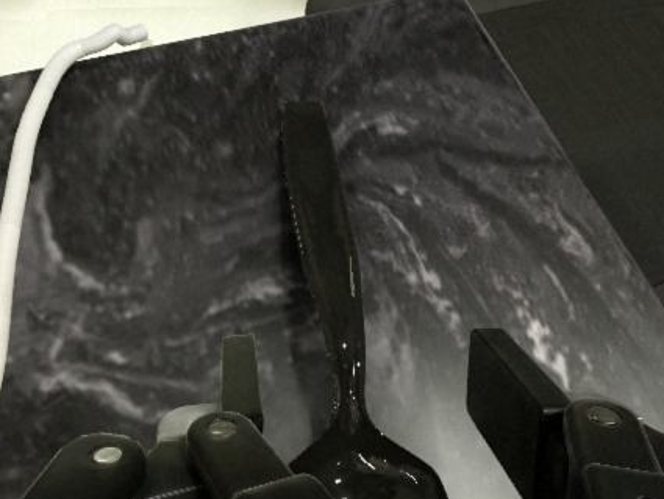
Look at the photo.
[INFO] gripper line-up move for the black spoon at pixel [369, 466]: 1.9 cm right, 6.9 cm down
[INFO] gripper line-up move for the spot at pixel [69, 175]: 9.6 cm left, 1.6 cm up
[INFO] jaw tip to the spot at pixel [356, 32] distance: 22.9 cm
[INFO] forward distance from the fingertips along the approach axis to the black spoon: 6.1 cm
[INFO] the spot at pixel [69, 175] approach depth from fingertips: 14.8 cm
